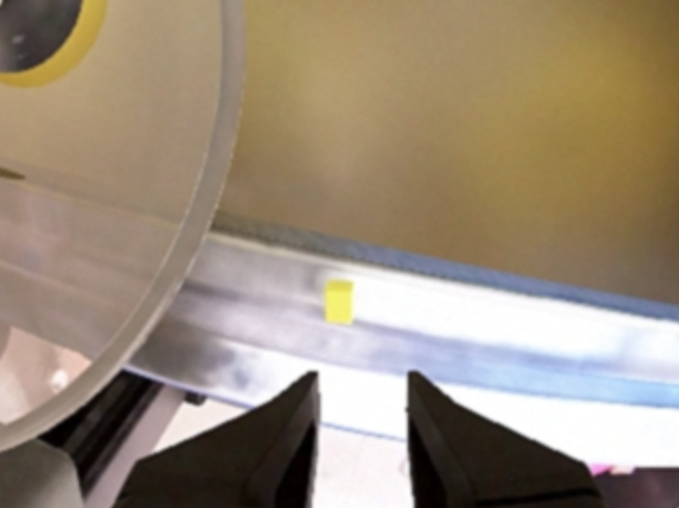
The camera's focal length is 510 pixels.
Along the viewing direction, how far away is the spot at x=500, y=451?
7.5 cm

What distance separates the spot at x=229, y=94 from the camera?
14.0 cm

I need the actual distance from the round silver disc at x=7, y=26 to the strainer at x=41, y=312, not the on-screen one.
12.5 cm

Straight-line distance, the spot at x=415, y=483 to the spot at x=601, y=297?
11.8 cm

